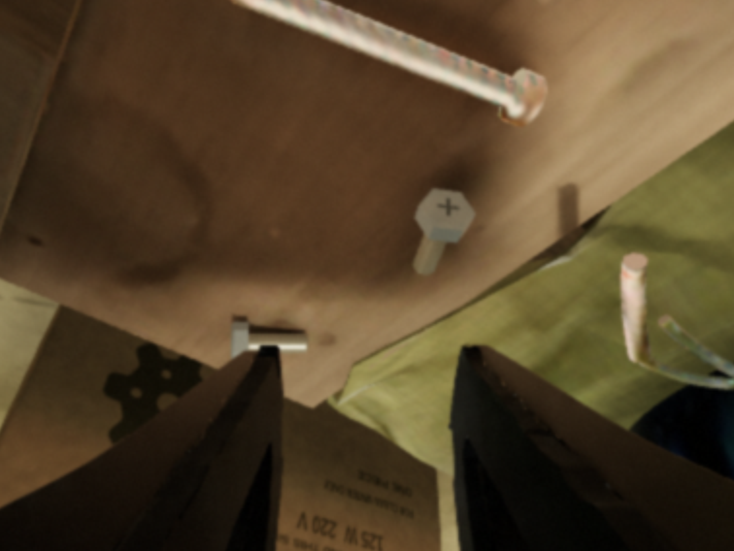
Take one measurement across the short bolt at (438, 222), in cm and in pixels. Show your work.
Real size: about 1.5 cm
Opposite edges: (417, 251), (461, 192)
Apparent size = sqrt((461 - 417)^2 + (251 - 192)^2) = 74 px
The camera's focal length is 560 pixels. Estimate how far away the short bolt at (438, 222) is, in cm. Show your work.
Distance = focal length * real size / apparent size = 560 * 1.5 / 74 = 11.4 cm
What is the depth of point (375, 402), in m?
0.19
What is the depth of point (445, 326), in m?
0.15
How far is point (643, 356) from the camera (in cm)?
10.1
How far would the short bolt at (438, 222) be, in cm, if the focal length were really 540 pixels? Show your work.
Distance = focal length * real size / apparent size = 540 * 1.5 / 74 = 10.9 cm
